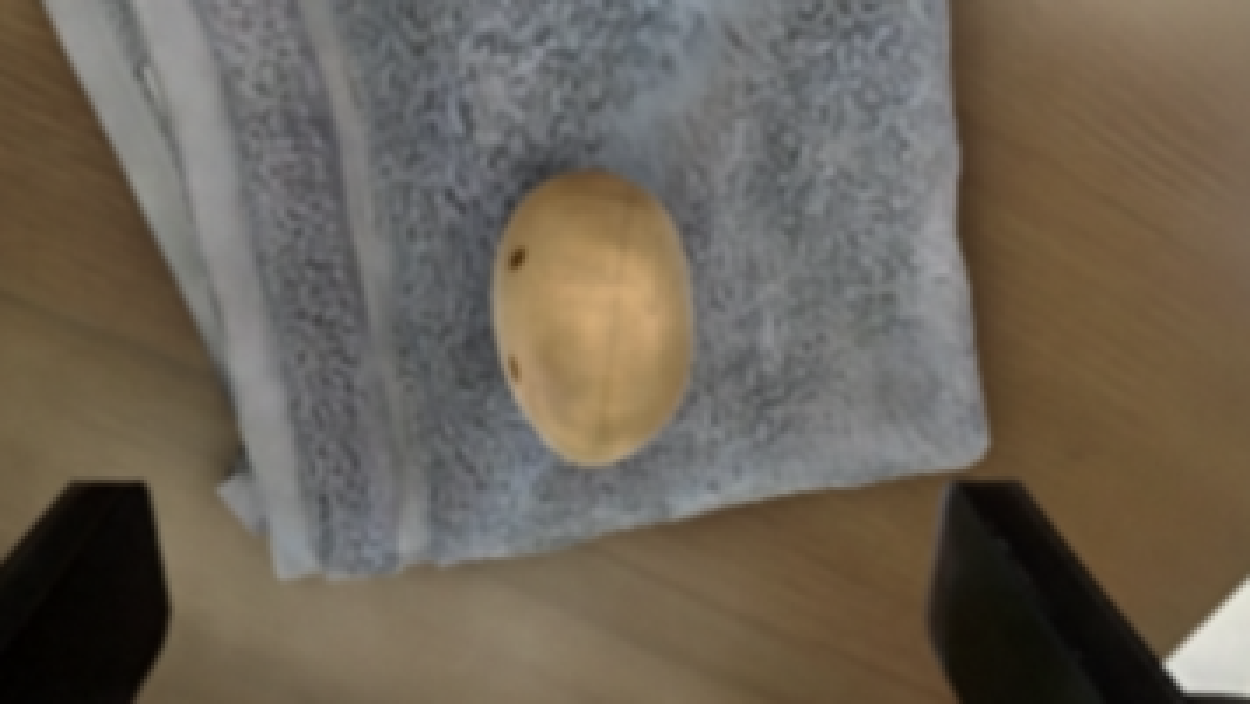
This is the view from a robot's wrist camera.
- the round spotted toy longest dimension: 2 inches.
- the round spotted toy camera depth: 6 inches.
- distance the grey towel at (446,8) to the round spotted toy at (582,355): 3 inches.
